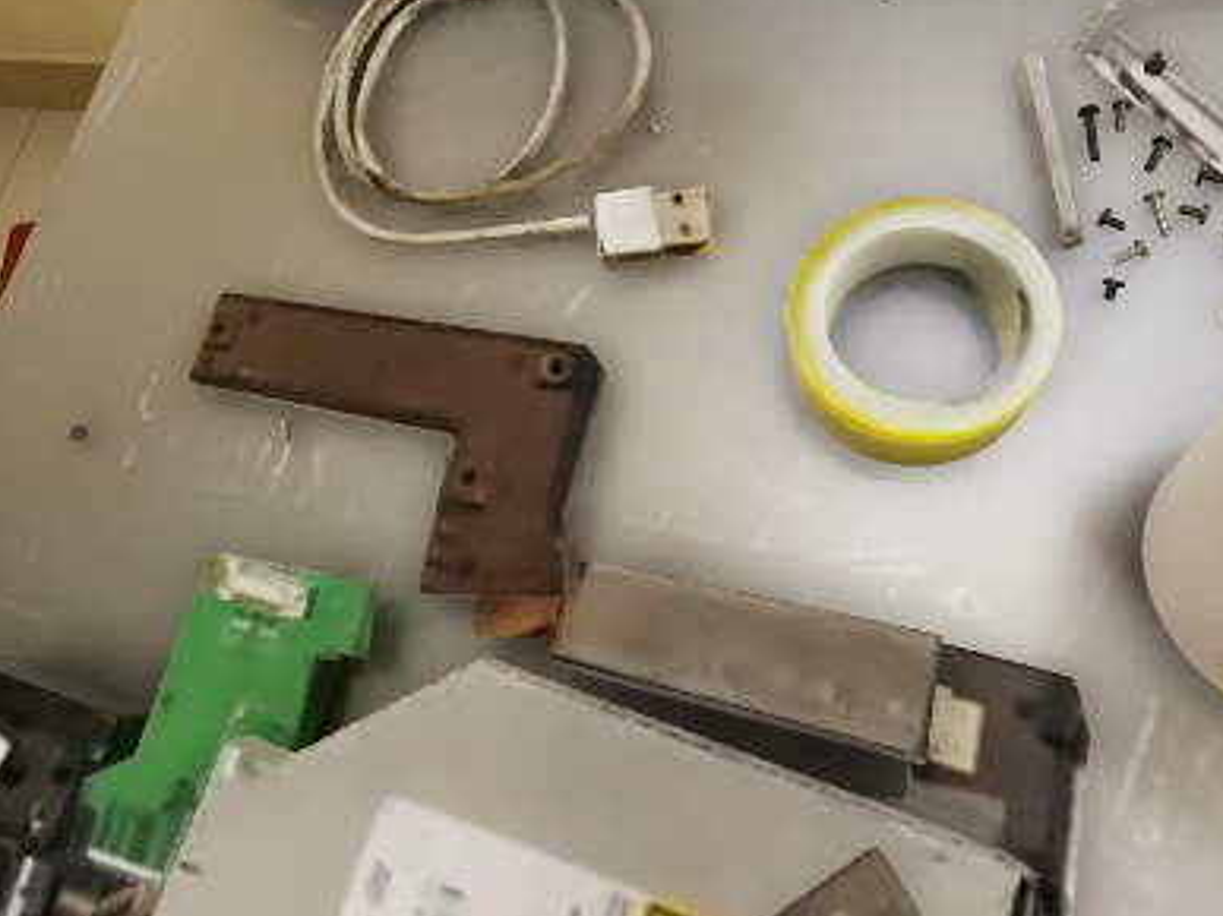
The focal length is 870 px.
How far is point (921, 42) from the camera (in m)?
0.206
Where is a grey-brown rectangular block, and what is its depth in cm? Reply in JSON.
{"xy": [835, 690], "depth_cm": 13.9}
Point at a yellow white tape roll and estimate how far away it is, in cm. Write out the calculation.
Location: (1000, 279)
Edges: (786, 331), (1061, 331)
Span in pixels = 1061 - 786 = 275 px
Real span ≈ 4.8 cm
Depth = focal length × real span / span in pixels = 870 × 4.8 / 275 = 15.2 cm
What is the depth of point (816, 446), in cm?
17.9
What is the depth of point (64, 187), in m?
0.249
